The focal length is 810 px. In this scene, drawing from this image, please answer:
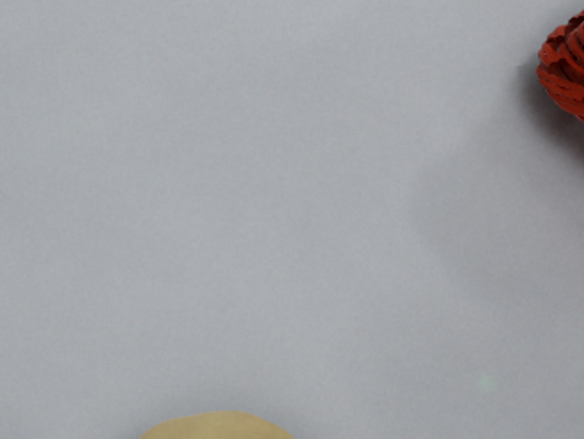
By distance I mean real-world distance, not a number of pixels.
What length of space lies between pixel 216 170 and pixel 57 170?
0.053 meters

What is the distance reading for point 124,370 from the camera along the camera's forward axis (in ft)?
0.757

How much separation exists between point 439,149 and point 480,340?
0.237ft

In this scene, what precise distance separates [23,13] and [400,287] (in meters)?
0.178

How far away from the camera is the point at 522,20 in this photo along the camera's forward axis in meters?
0.323

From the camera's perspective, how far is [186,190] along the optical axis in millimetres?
269

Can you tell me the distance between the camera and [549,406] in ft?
0.768

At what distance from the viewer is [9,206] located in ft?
0.854

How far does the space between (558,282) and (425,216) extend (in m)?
0.045

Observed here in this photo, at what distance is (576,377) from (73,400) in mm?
145

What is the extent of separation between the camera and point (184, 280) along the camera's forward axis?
0.818 ft

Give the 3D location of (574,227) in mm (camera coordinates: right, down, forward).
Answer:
(90, 3, 270)

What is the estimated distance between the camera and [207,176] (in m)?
0.272

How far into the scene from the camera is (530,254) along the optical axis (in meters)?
0.263

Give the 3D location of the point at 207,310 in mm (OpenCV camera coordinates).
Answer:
(-26, 28, 244)

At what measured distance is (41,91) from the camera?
0.289 metres

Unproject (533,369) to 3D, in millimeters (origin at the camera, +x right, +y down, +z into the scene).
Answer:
(70, 44, 240)
